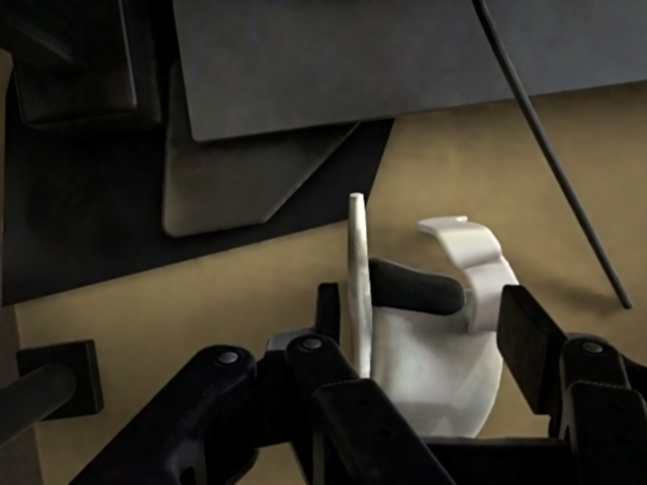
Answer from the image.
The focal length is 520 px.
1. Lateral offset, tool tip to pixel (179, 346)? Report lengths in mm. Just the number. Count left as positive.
155
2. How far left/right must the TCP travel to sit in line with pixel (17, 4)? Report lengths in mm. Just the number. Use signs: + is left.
191
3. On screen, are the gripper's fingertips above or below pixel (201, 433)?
above
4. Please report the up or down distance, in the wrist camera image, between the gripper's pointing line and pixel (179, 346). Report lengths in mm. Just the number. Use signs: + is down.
145
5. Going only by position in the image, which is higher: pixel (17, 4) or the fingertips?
pixel (17, 4)
